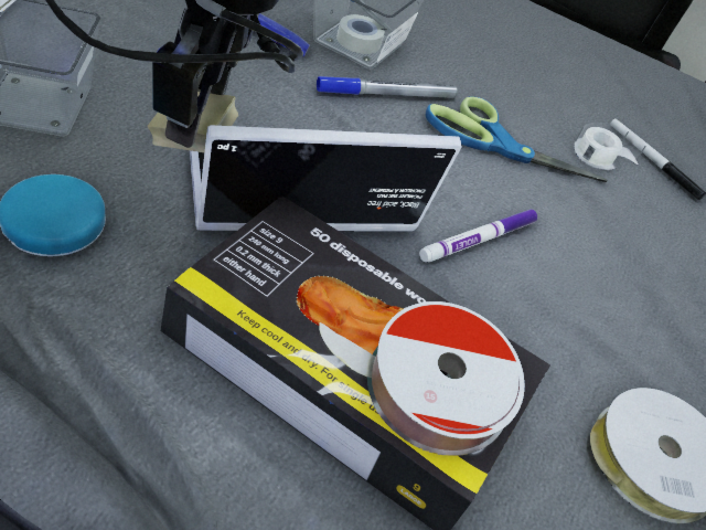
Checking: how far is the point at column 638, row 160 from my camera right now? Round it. 82 cm
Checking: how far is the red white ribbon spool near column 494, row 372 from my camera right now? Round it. 46 cm
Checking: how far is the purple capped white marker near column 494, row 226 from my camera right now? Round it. 67 cm
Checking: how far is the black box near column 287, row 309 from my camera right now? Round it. 50 cm
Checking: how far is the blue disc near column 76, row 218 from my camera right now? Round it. 56 cm
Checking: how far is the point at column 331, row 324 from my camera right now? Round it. 50 cm
